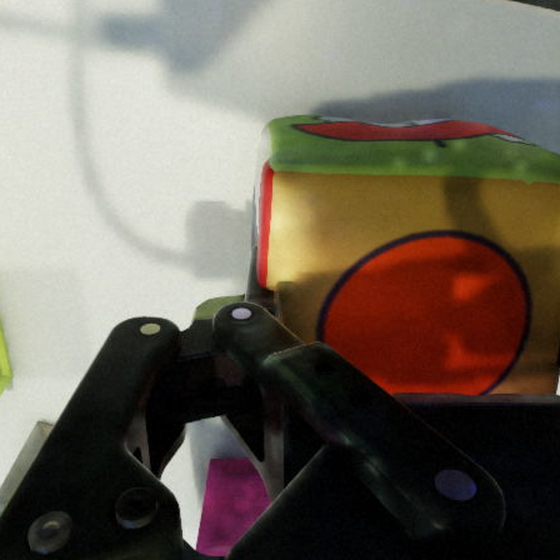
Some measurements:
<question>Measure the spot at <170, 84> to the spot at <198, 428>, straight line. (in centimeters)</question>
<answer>Around 15.7 centimetres.</answer>
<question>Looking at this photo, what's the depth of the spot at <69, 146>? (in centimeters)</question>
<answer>Around 20.9 centimetres.</answer>
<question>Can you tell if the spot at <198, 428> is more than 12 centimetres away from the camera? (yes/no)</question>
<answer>Yes.</answer>
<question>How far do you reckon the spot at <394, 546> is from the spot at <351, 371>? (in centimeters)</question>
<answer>Around 2.7 centimetres.</answer>
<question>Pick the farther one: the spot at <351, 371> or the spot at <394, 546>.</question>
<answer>The spot at <351, 371>.</answer>
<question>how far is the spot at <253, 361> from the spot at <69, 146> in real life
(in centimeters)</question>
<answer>Around 14.6 centimetres.</answer>
